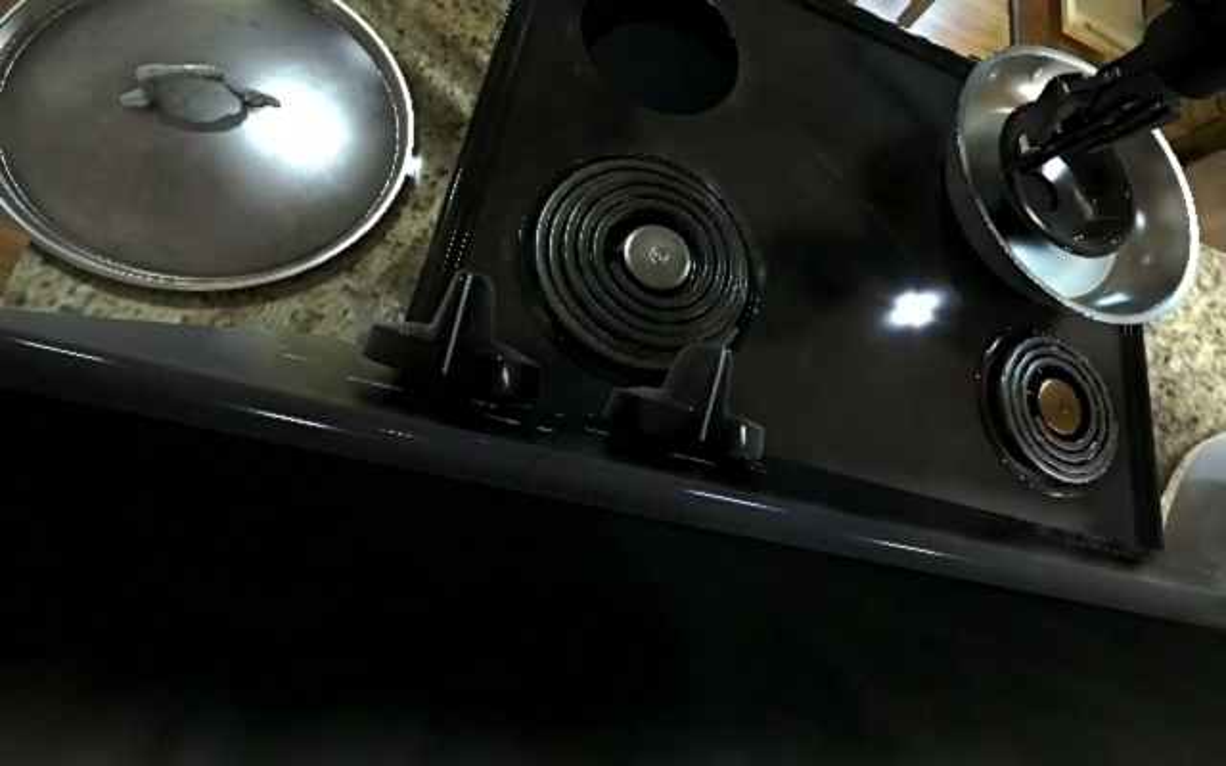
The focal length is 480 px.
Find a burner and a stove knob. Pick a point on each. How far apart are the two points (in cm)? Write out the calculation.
Burner: at (663, 263), depth ≈ 38.9 cm
Stove knob: at (694, 385), depth ≈ 13.6 cm
Difference in the image plane ≈ 10.0 cm
Depth difference = 38.9 − 13.6 = 25.3 cm
Straight-line distance = √(difference in the image plane² + depth difference²) = √(10.0² + 25.3²) = 27.2 cm
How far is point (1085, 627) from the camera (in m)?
0.10
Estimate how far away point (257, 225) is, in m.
0.39
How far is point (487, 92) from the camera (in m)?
0.40
